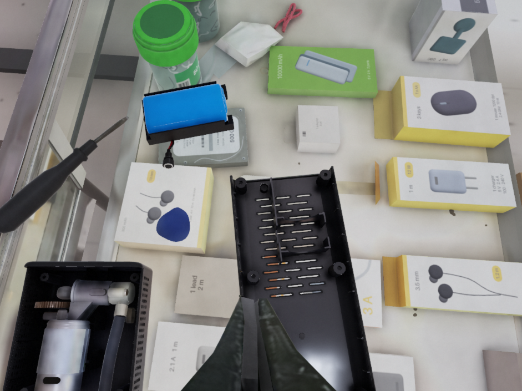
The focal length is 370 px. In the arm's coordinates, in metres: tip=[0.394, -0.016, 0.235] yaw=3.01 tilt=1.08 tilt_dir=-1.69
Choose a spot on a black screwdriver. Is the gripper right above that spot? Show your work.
Black screwdriver: at (4, 217)
Where the gripper would land: (251, 309)
Offset right in the picture ≈ -0.190 m
Offset up in the picture ≈ 0.068 m
Picture right, in the arm's axes = (cos(yaw), sin(yaw)) = (cos(3.01), sin(3.01)) = (-0.991, 0.131)
Picture up, in the arm's axes = (-sin(yaw), cos(yaw)) = (-0.131, -0.991)
Move = offset right × picture right + offset up × picture up = -0.190 × (-0.991, 0.131) + 0.068 × (-0.131, -0.991) = (0.179, -0.092) m
Goal = tip + move = (0.394, -0.016) + (0.179, -0.092) = (0.573, -0.108) m
Distance to move = √(0.179² + (-0.092)²) = 0.201 m
Lined up (within 0.02 m)? 0.201 ≥ 0.02, so no
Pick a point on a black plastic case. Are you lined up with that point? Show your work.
Black plastic case: at (343, 339)
Where the gripper would land: (251, 309)
Offset right in the picture ≈ 0.067 m
Offset up in the picture ≈ -0.020 m
Picture right, in the arm's axes = (cos(yaw), sin(yaw)) = (cos(3.01), sin(3.01)) = (-0.991, 0.131)
Picture up, in the arm's axes = (-sin(yaw), cos(yaw)) = (-0.131, -0.991)
Move = offset right × picture right + offset up × picture up = 0.067 × (-0.991, 0.131) + (-0.020) × (-0.131, -0.991) = (-0.064, 0.029) m
Goal = tip + move = (0.394, -0.016) + (-0.064, 0.029) = (0.330, 0.013) m
Distance to move = √((-0.064)² + 0.029²) = 0.070 m
Lined up (within 0.02 m)? 0.070 ≥ 0.02, so no
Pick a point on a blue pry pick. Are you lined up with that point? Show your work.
Blue pry pick: at (175, 228)
Where the gripper would land: (251, 309)
Offset right in the picture ≈ -0.061 m
Offset up in the picture ≈ 0.063 m
Picture right, in the arm's axes = (cos(yaw), sin(yaw)) = (cos(3.01), sin(3.01)) = (-0.991, 0.131)
Picture up, in the arm's axes = (-sin(yaw), cos(yaw)) = (-0.131, -0.991)
Move = offset right × picture right + offset up × picture up = -0.061 × (-0.991, 0.131) + 0.063 × (-0.131, -0.991) = (0.052, -0.070) m
Goal = tip + move = (0.394, -0.016) + (0.052, -0.070) = (0.446, -0.086) m
Distance to move = √(0.052² + (-0.070)²) = 0.087 m
Lined up (within 0.02 m)? 0.087 ≥ 0.02, so no
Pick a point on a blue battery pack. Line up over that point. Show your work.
Blue battery pack: at (164, 119)
Where the gripper would land: (251, 309)
Offset right in the picture ≈ -0.070 m
Offset up in the picture ≈ 0.151 m
Picture right, in the arm's axes = (cos(yaw), sin(yaw)) = (cos(3.01), sin(3.01)) = (-0.991, 0.131)
Picture up, in the arm's axes = (-sin(yaw), cos(yaw)) = (-0.131, -0.991)
Move = offset right × picture right + offset up × picture up = -0.070 × (-0.991, 0.131) + 0.151 × (-0.131, -0.991) = (0.050, -0.159) m
Goal = tip + move = (0.394, -0.016) + (0.050, -0.159) = (0.444, -0.175) m
Distance to move = √(0.050² + (-0.159)²) = 0.167 m
Lined up already (within 0.02 m)? 0.167 ≥ 0.02, so no
